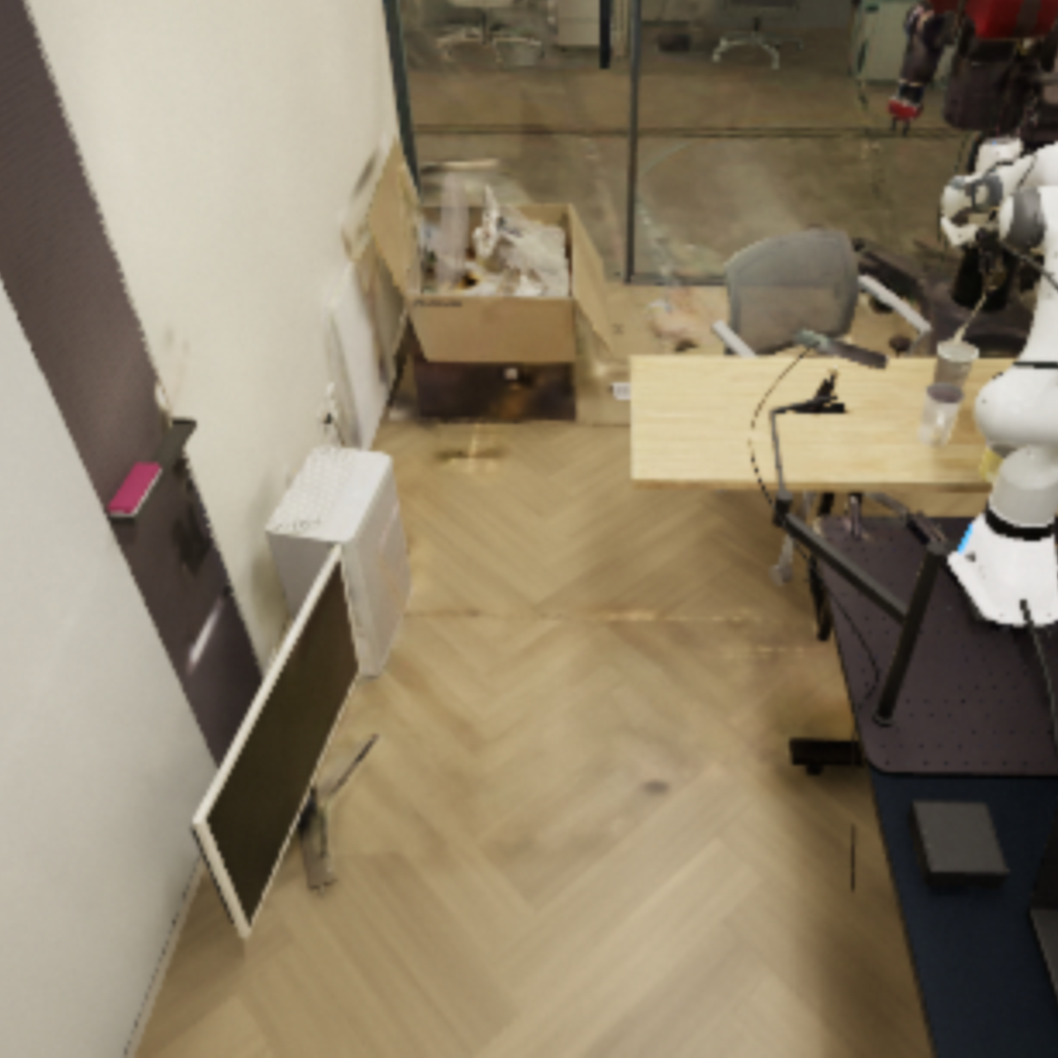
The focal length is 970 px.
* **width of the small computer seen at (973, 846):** 0.12 m
